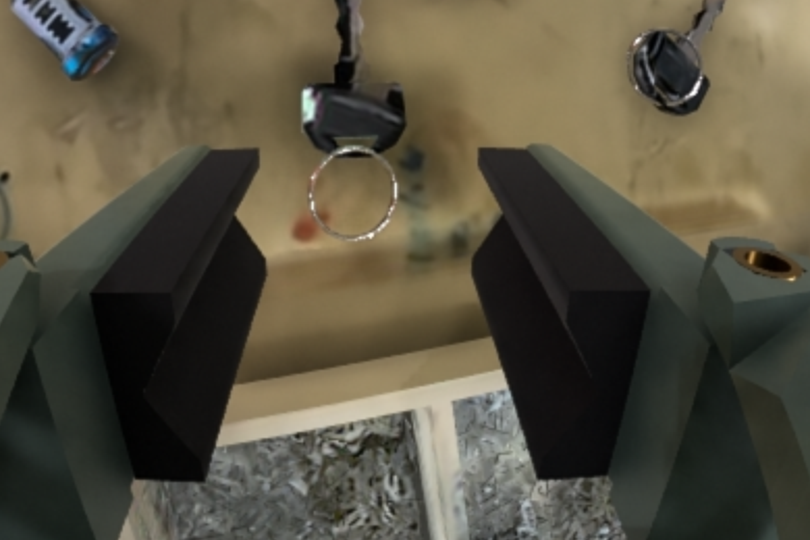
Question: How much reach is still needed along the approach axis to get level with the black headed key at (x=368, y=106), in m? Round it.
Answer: 0.07 meters

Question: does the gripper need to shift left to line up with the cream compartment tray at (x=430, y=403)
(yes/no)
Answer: no

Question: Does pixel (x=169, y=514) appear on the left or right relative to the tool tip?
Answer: left

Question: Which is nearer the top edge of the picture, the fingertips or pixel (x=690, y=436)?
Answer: the fingertips

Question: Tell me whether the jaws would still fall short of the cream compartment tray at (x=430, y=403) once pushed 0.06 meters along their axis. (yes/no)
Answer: no

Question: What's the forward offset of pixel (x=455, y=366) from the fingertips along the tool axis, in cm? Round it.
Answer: 4 centimeters

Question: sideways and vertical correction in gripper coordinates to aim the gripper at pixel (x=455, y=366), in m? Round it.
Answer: right: 0.02 meters, down: 0.05 meters

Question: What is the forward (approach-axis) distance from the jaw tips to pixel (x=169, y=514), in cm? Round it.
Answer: 3 centimeters

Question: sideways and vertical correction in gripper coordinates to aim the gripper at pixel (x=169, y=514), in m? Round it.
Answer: left: 0.06 meters, down: 0.10 meters

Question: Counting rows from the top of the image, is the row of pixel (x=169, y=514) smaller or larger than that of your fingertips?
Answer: larger

